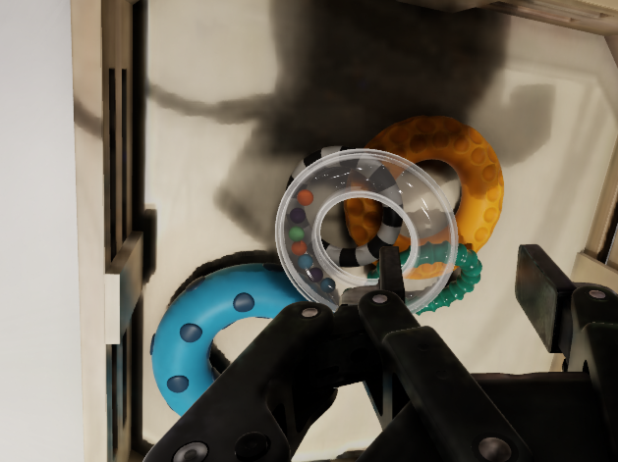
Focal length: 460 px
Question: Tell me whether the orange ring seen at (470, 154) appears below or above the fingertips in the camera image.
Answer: above

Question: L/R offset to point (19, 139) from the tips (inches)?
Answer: left 7 in

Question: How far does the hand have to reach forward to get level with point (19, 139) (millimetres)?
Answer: 43 mm

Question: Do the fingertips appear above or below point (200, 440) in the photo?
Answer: above

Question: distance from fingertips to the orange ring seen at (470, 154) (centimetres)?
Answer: 8 cm

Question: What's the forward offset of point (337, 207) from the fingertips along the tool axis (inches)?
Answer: 3 in

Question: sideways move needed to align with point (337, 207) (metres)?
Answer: left 0.05 m

